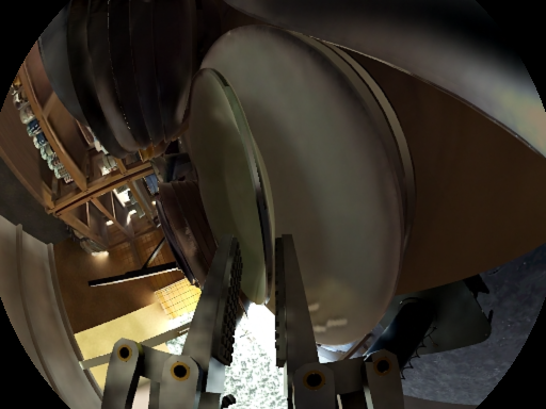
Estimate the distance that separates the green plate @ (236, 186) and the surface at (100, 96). 108mm
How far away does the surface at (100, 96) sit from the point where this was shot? 72mm
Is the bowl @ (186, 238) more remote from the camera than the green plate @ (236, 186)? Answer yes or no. yes
